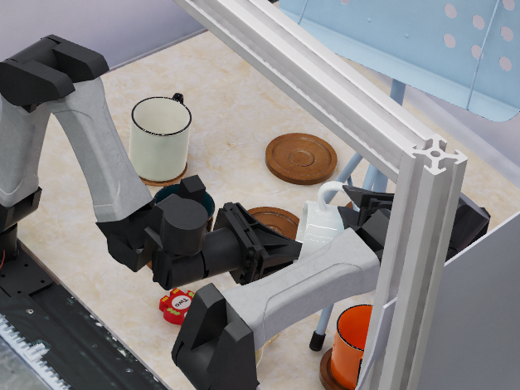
(1) Would you mind estimating how wide the brown coaster at <309, 168> is?
Options: 0.11 m | 0.07 m
Solution: 0.11 m
